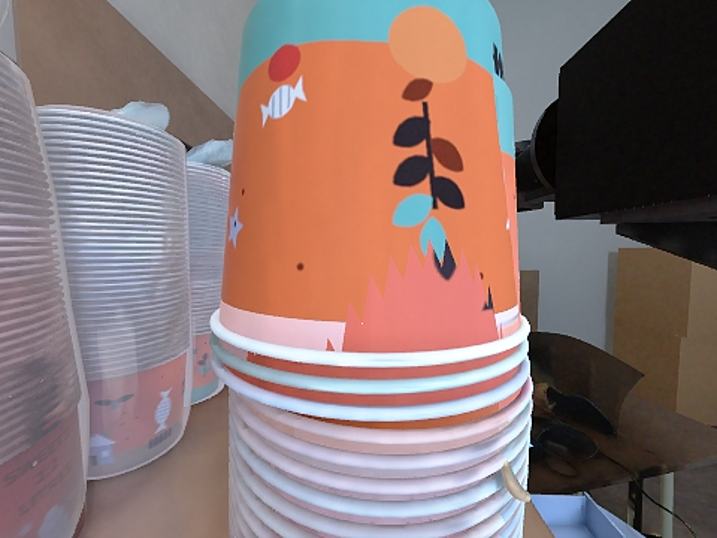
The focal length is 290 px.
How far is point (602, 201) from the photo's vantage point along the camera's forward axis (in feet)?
1.322

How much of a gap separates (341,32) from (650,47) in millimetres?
444

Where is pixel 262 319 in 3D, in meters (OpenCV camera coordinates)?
(-0.035, 0.018, 0.103)

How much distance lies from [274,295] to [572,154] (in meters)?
0.543

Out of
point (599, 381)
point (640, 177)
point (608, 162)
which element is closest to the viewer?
point (640, 177)

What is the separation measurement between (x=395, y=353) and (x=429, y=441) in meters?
0.033

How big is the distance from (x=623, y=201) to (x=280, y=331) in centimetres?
46.1

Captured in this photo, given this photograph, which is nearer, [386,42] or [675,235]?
[386,42]

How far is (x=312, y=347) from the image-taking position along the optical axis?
9.5 centimetres

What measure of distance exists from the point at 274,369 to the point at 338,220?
0.055 metres

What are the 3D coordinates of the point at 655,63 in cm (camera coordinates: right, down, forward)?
(32.7, -22.8, 33.0)

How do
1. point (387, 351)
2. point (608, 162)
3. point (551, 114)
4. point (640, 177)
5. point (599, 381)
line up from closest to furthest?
point (387, 351) → point (640, 177) → point (608, 162) → point (551, 114) → point (599, 381)

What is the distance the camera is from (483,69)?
0.110 meters

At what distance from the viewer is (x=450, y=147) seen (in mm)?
100

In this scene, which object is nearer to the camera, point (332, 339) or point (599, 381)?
point (332, 339)

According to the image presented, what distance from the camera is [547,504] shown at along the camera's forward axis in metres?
0.360

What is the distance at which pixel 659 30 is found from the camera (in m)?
0.324

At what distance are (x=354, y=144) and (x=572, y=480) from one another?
2.695 ft

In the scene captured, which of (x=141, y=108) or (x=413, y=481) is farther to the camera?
(x=141, y=108)

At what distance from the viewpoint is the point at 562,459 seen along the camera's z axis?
66.3 centimetres

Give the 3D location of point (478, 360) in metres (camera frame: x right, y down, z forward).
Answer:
(0.041, 0.032, 0.102)

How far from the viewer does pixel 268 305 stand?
0.333ft

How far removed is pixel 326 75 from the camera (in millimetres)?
97
